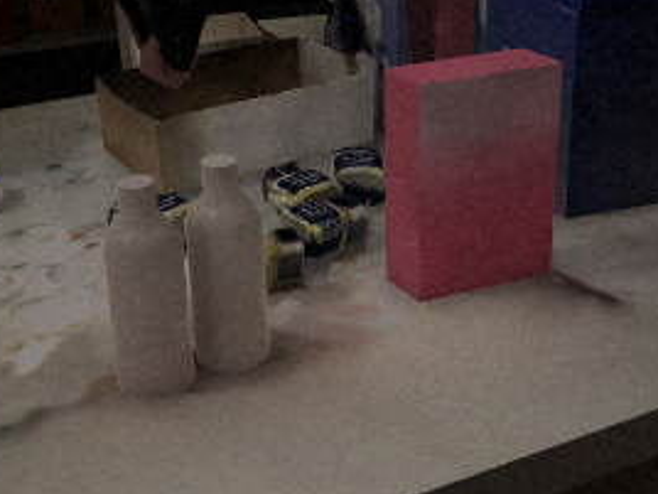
I'd like to know the distance between the white bottle located at (232, 264) and the pink box located at (484, 217). Measure in inches.
My estimate is 6.4 inches.
distance camera the pink box located at (484, 217)
Measure in inches.
Maybe 25.2 inches.
how much farther is the surface at (342, 328) compared to the surface at (175, 264)
Measure in inches.
3.2 inches farther.
Less than 15 inches from the camera: is that where the surface at (504, 165) is? Return a boolean.
False
What depth would a depth sensor at the camera report for the white bottle located at (232, 264)? Measure in inches.
I'd estimate 22.1 inches.
